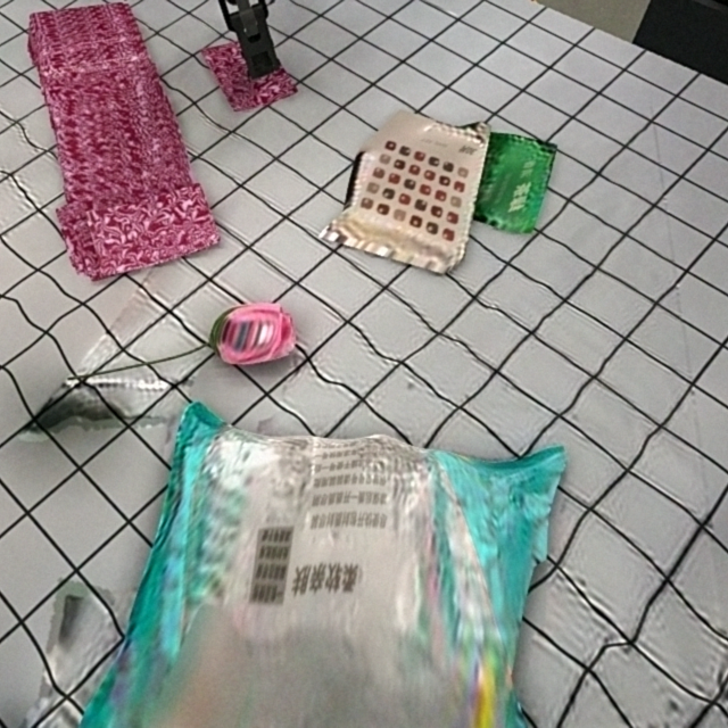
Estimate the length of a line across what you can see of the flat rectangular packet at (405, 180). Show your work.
Real size ≈ 9.7 cm
Opposite edges: (352, 165), (475, 201)
Size in pixels = √((475 − 352)² + (201 − 165)²) = 128 px
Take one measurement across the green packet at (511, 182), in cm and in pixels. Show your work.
Real size ≈ 4.8 cm
Opposite edges: (481, 176), (545, 190)
Size in pixels = √((545 − 481)² + (190 − 176)²) = 66 px
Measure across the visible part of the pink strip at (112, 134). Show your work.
Real size ≈ 9.9 cm
Opposite edges: (57, 145), (178, 123)
Size in pixels = √((178 − 57)² + (145 − 123)²) = 123 px
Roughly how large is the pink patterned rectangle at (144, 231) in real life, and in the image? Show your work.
Real size ≈ 8.8 cm
Opposite edges: (94, 244), (211, 214)
Size in pixels = √((211 − 94)² + (244 − 214)²) = 121 px
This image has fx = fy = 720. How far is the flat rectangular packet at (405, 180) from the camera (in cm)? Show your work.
Distance from the camera = focal length × real size ÷ size in pixels = 720 × 9.7 ÷ 128 = 54.6 cm
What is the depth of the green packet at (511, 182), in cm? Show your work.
Distance from the camera = focal length × real size ÷ size in pixels = 720 × 4.8 ÷ 66 = 52.4 cm
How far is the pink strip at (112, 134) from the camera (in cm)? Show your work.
Distance from the camera = focal length × real size ÷ size in pixels = 720 × 9.9 ÷ 123 = 58.0 cm
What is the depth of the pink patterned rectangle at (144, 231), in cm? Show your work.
Distance from the camera = focal length × real size ÷ size in pixels = 720 × 8.8 ÷ 121 = 52.4 cm
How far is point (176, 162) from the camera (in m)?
0.564
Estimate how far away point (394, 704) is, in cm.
34.8
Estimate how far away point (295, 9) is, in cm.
66.1
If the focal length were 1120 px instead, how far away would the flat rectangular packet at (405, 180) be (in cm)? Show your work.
Distance from the camera = focal length × real size ÷ size in pixels = 1120 × 9.7 ÷ 128 = 84.9 cm
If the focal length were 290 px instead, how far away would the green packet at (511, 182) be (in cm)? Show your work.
Distance from the camera = focal length × real size ÷ size in pixels = 290 × 4.8 ÷ 66 = 21.1 cm
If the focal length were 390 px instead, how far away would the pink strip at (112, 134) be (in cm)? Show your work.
Distance from the camera = focal length × real size ÷ size in pixels = 390 × 9.9 ÷ 123 = 31.4 cm
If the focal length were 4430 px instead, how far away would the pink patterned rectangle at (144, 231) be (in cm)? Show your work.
Distance from the camera = focal length × real size ÷ size in pixels = 4430 × 8.8 ÷ 121 = 322.2 cm
